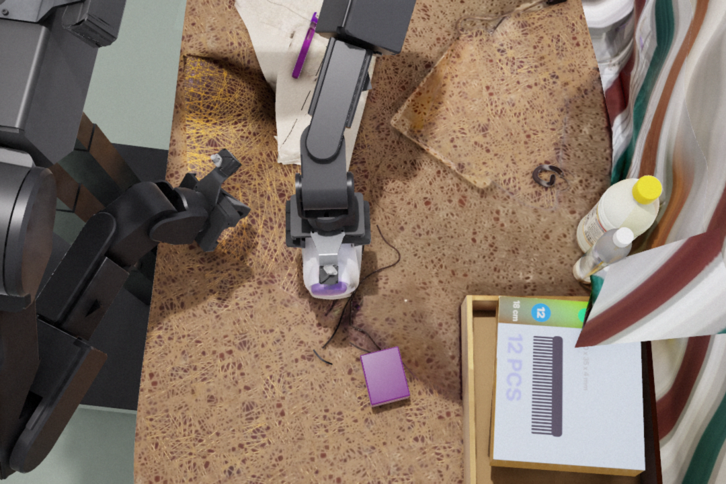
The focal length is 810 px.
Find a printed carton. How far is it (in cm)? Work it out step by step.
Position in the image: (544, 374)
Edges: (567, 471), (574, 300)
Size in pixels = sqrt((574 - 567)**2 + (471 - 300)**2) = 171 px
Actual size ~ 25.6 cm
Depth = focal length * actual size / size in pixels = 810 * 25.6 / 171 = 121.3 cm
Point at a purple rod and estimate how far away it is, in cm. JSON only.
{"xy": [300, 59], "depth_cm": 143.2}
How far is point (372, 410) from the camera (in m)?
1.293
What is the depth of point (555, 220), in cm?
140.5
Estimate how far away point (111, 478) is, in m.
1.927
